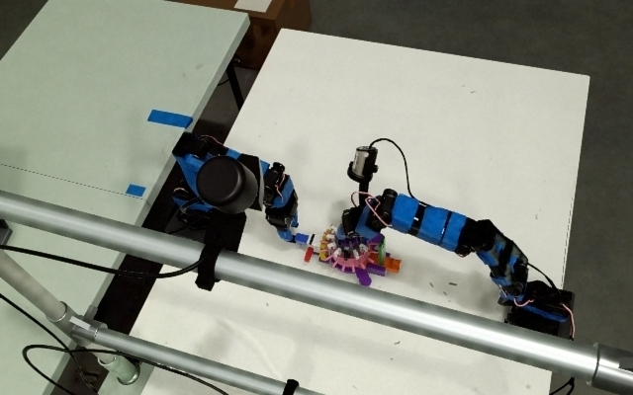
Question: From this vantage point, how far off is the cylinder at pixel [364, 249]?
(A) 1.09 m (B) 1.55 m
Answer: (A)

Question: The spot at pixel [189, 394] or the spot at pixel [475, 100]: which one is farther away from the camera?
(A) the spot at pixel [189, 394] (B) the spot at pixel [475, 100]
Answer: (B)

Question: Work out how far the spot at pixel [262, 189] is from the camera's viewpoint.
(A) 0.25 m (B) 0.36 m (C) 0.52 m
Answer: (C)

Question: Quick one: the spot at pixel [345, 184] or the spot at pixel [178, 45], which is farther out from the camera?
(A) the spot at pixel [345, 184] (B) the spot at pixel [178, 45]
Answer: (B)

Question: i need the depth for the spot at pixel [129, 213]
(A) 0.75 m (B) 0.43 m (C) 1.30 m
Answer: (C)

